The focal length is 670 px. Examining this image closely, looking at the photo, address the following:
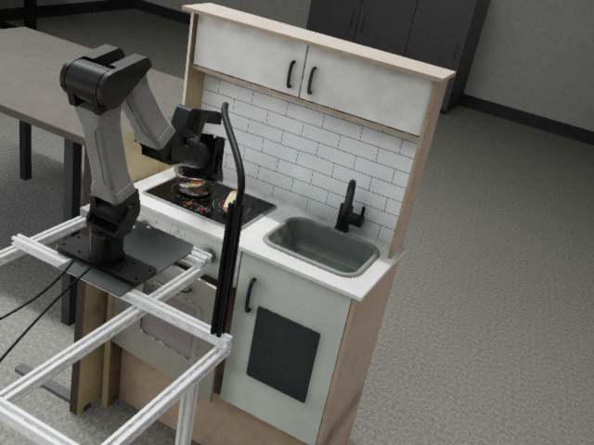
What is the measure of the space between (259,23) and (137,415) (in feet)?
2.972

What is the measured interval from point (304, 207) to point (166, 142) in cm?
50.1

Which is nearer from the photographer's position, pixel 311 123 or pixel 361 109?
pixel 361 109

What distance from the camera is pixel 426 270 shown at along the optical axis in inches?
116.75

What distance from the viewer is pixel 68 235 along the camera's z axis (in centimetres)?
205.8

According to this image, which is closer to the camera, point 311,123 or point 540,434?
point 311,123

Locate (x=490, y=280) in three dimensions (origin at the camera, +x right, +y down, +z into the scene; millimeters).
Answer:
(856, 257, 2983)

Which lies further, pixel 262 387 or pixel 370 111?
pixel 262 387

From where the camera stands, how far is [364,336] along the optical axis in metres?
1.585

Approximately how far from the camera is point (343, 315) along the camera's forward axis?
56.07 inches

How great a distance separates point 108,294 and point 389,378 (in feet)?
3.280

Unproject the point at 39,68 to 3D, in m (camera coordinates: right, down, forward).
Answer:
(-0.899, -0.540, 2.356)

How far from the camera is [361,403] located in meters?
2.116

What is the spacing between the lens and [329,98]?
1501mm

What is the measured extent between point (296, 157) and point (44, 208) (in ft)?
5.313

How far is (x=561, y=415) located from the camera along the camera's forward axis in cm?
223.2

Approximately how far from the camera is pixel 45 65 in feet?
7.859
